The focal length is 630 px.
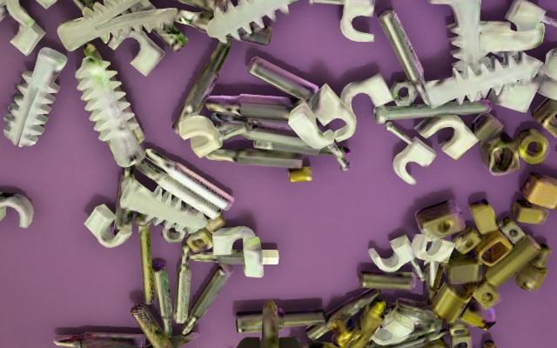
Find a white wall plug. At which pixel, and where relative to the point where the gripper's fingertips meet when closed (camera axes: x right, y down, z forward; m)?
[251,7], offset (-0.005, -0.076, 0.044)

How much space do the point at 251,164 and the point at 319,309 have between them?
0.193 ft

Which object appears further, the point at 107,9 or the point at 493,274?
the point at 493,274

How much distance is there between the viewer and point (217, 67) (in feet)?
0.55

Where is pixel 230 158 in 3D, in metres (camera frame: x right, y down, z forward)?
(-0.014, -0.004, 0.180)

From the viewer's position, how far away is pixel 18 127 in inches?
6.71

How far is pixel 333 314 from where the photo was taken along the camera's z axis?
8.22 inches

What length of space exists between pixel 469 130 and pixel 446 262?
0.137ft

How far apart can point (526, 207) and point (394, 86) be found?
59mm

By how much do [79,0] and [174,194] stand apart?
59mm

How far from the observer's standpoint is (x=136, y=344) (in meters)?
0.21

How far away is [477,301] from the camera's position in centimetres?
21.1

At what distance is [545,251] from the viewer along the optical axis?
20.1 cm

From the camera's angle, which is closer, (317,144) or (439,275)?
(317,144)

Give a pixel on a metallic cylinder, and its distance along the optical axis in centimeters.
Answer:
(372, 276), 20.2 centimeters

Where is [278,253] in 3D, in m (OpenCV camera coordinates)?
(0.000, 0.025, 0.197)

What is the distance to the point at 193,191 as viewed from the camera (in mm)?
185

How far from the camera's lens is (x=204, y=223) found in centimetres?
18.9

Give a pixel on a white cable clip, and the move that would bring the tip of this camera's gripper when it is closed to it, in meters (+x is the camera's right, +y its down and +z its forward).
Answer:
[253,250], offset (-0.006, -0.012, 0.072)

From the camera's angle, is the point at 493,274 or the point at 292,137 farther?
the point at 493,274
